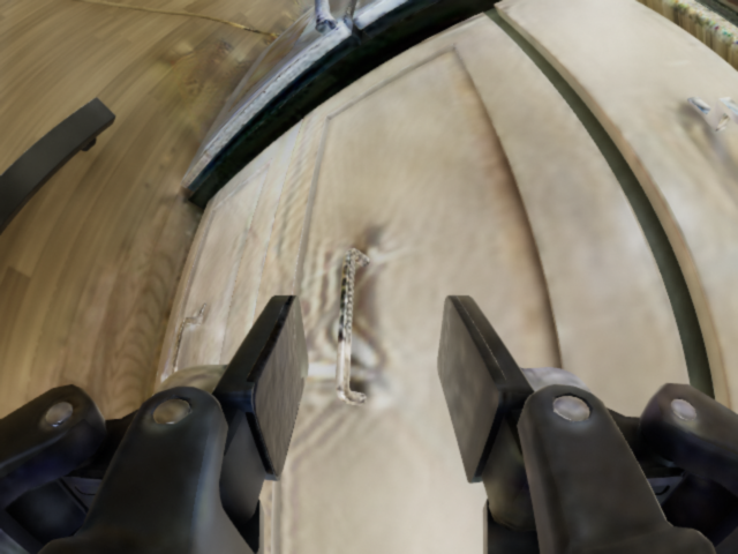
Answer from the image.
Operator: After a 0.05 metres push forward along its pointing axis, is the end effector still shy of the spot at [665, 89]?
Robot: yep
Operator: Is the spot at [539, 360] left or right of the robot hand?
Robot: right
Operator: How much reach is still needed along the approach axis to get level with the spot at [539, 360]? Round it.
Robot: 0.04 metres
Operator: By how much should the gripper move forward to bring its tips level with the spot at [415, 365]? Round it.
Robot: 0.07 metres
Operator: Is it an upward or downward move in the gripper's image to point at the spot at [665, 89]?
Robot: up
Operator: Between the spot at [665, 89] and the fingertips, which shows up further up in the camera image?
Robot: the spot at [665, 89]
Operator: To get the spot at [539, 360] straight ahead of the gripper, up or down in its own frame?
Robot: down
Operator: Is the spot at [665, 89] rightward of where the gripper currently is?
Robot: yep
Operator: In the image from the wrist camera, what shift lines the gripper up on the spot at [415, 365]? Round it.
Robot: right by 0.02 metres; down by 0.06 metres
